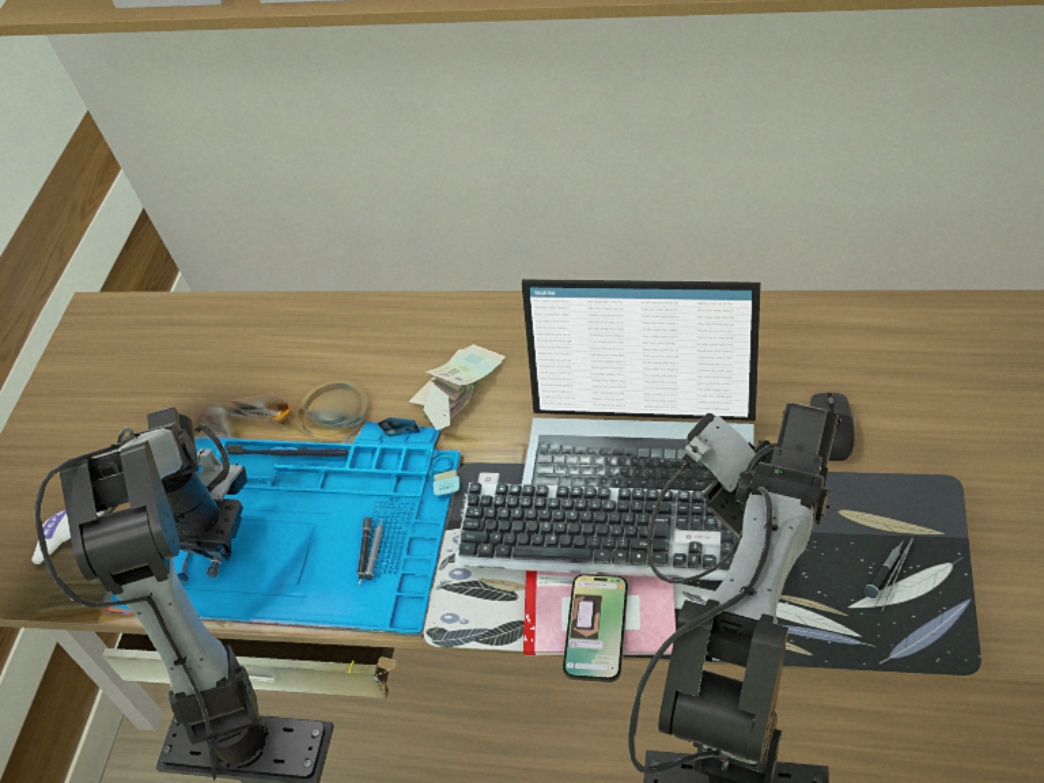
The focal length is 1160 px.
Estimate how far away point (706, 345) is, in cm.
159.3
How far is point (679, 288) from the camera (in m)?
1.551
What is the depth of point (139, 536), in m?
1.180
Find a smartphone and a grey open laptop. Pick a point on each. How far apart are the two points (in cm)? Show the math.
Smartphone: pixel (604, 621), depth ≈ 148.7 cm
Grey open laptop: pixel (605, 360), depth ≈ 163.5 cm
Gap in the image plane ≈ 33.8 cm
Depth gap = 163.5 − 148.7 = 14.8 cm
Distance = √(gap in the image plane² + depth gap²) = √(33.8² + 14.8²) = 36.9 cm
